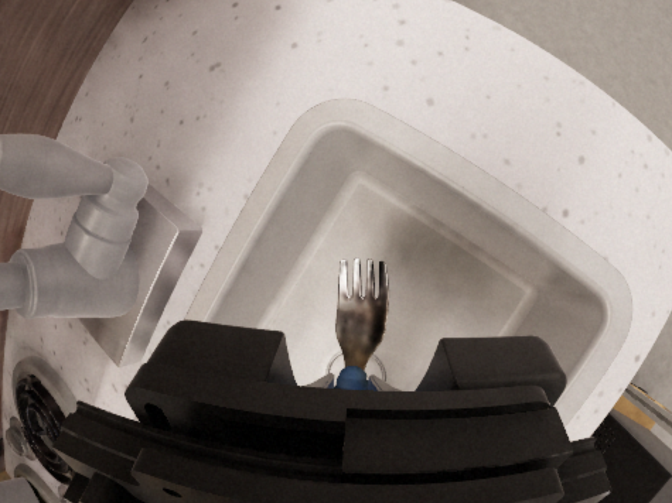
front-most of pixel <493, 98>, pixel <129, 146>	pixel <493, 98>
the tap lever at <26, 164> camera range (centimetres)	7.3
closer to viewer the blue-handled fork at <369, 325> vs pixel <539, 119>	pixel <539, 119>
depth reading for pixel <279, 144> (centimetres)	14.9
